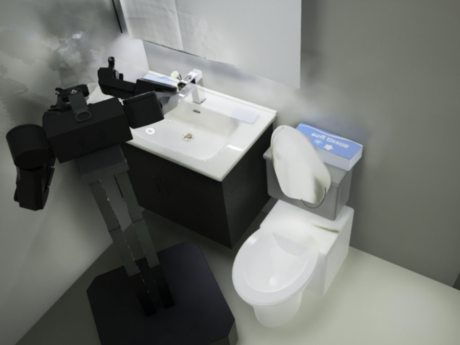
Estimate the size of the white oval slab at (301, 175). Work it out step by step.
Actual size: about 40.0 cm
Endpoints: (274, 131), (318, 202)
Apparent size = sqrt((318 - 274)^2 + (202 - 131)^2) = 84 px
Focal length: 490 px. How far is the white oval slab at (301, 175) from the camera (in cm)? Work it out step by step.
Distance from the camera = focal length * actual size / apparent size = 490 * 40.0 / 84 = 233.3 cm
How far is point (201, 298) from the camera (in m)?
2.426
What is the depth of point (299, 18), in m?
1.828
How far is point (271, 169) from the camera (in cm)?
244.1
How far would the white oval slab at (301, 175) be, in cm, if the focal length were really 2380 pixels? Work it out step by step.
Distance from the camera = focal length * actual size / apparent size = 2380 * 40.0 / 84 = 1133.3 cm
